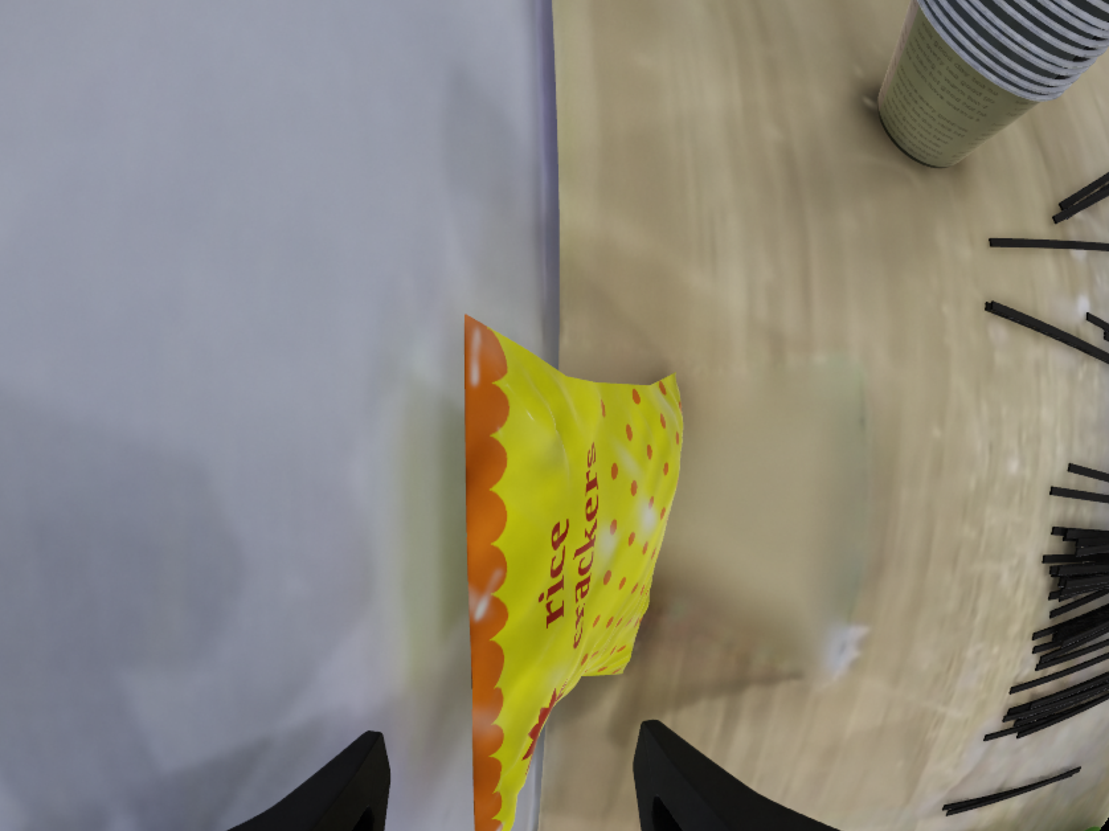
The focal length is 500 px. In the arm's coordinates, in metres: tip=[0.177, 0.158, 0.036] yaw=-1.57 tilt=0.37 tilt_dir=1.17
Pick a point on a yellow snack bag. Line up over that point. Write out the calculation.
Yellow snack bag: at (559, 552)
Going straight down, the gripper lands at: (561, 663)
Gap right in the image: about -0.001 m
Gap up in the image: about 0.031 m
Image right, in the arm's axes = (cos(yaw), sin(yaw)) = (cos(-1.57), sin(-1.57)) = (0.001, -1.000)
Image up, in the arm's axes = (-sin(yaw), cos(yaw)) = (1.000, 0.001)
Move = gap right * image right + gap up * image up = -0.001 * (0.001, -1.000) + 0.031 * (1.000, 0.001) = (0.031, 0.001) m
Goal = tip + move = (0.177, 0.158) + (0.031, 0.001) = (0.208, 0.159) m
Length of the move = sqrt(0.031^2 + 0.001^2) = 0.031 m
Lined up to begin with (within 0.02 m)? 0.031 >= 0.02, so no
